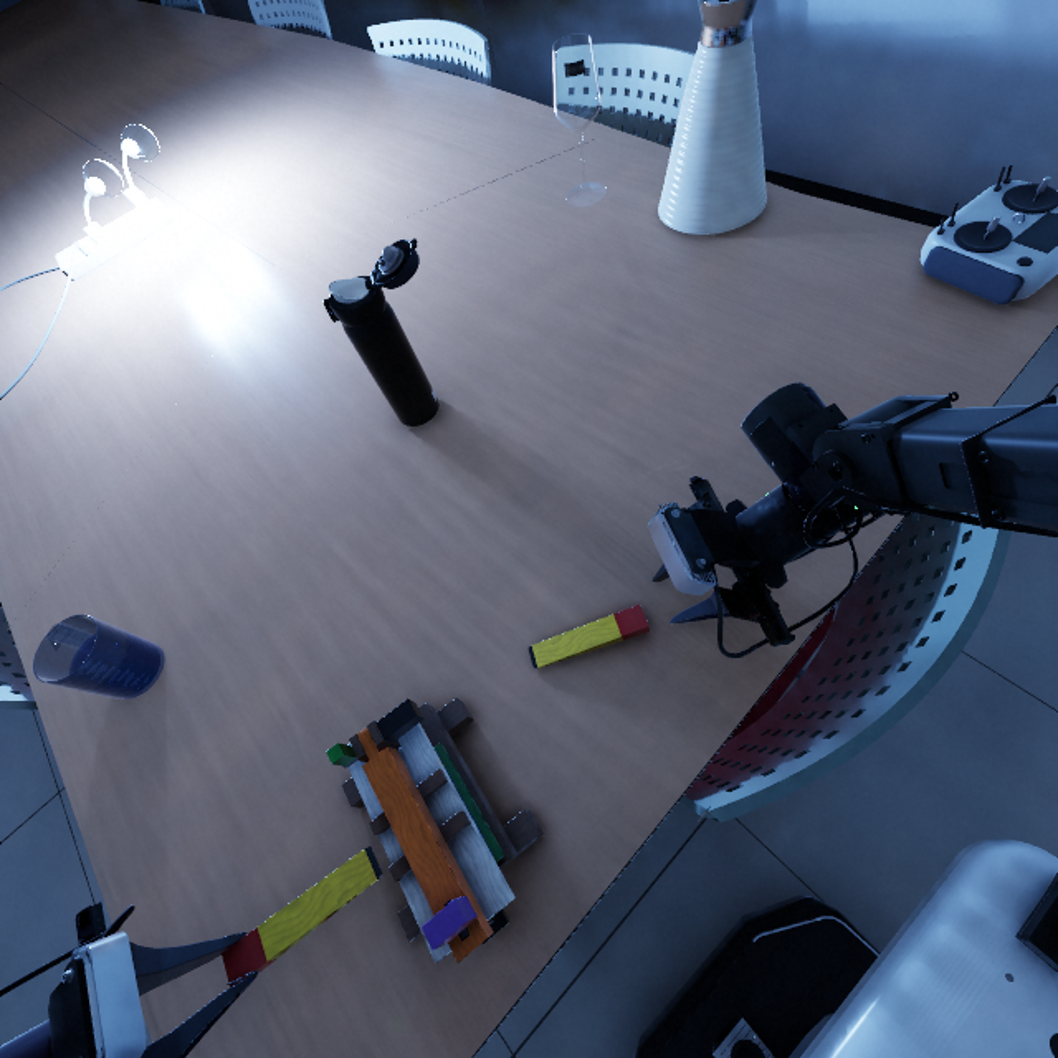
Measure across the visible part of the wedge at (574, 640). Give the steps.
Actual span ≈ 12.8 cm
Endpoints: (530, 655), (644, 618)
Apparent span = sqrt((644 - 530)^2 + (655 - 618)^2) = 120 px
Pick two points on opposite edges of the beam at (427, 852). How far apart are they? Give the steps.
Actual span ≈ 18.4 cm
Endpoints: (365, 727), (475, 948)
Apparent span = sqrt((475 - 365)^2 + (948 - 727)^2) = 247 px
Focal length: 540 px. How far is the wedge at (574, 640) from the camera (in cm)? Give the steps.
Distance from the camera = focal length * actual span / apparent span = 540 * 12.8 / 120 = 57.6 cm
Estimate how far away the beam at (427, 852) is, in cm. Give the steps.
Distance from the camera = focal length * actual span / apparent span = 540 * 18.4 / 247 = 40.2 cm
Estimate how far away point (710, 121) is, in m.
0.754
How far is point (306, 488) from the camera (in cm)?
77.4
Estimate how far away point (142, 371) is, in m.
1.008
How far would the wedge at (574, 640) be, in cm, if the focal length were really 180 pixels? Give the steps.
Distance from the camera = focal length * actual span / apparent span = 180 * 12.8 / 120 = 19.2 cm
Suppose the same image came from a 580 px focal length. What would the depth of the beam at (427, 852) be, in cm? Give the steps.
Distance from the camera = focal length * actual span / apparent span = 580 * 18.4 / 247 = 43.2 cm
